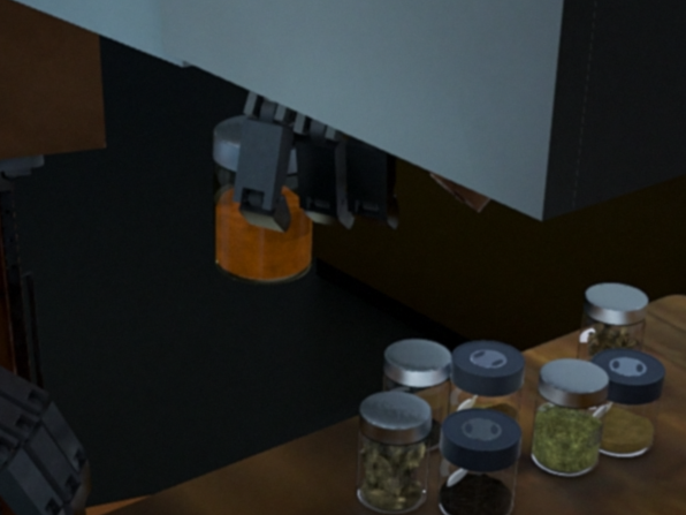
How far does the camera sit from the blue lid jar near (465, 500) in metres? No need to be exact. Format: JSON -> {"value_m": 1.4}
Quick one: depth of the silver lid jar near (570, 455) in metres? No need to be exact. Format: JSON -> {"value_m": 1.5}
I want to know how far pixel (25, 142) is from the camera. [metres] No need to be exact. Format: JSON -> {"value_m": 1.4}
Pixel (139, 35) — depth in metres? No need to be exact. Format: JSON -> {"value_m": 0.8}
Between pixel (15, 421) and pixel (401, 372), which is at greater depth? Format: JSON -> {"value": "pixel (401, 372)"}
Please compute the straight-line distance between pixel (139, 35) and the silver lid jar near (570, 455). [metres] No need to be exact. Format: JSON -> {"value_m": 0.9}
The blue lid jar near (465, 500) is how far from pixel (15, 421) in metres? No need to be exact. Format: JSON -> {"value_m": 0.6}
